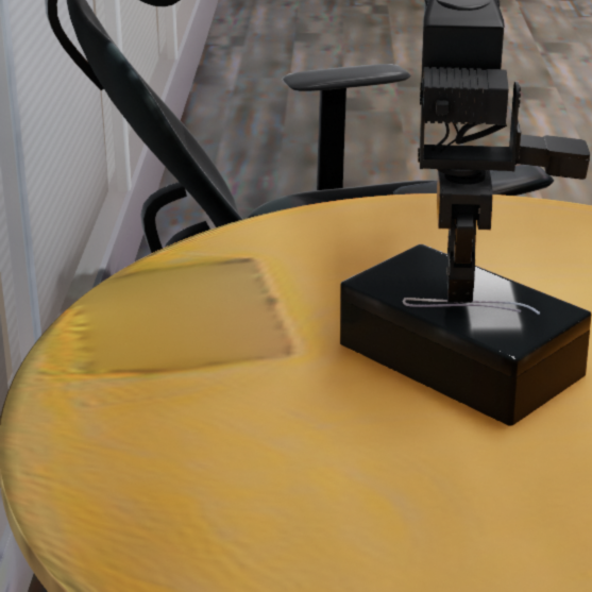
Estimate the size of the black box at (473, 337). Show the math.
Physical span ≈ 28.0 cm
Endpoints: (340, 284), (578, 380)
Span in pixels = sqrt((578 - 340)^2 + (380 - 284)^2) = 257 px
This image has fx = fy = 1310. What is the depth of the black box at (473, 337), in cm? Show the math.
Distance from the camera = focal length * physical span / span in pixels = 1310 * 28.0 / 257 = 142.7 cm
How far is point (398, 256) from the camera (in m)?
1.517
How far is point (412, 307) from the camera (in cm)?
140.6
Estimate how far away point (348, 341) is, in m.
1.473
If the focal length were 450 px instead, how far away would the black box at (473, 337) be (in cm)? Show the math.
Distance from the camera = focal length * physical span / span in pixels = 450 * 28.0 / 257 = 49.0 cm
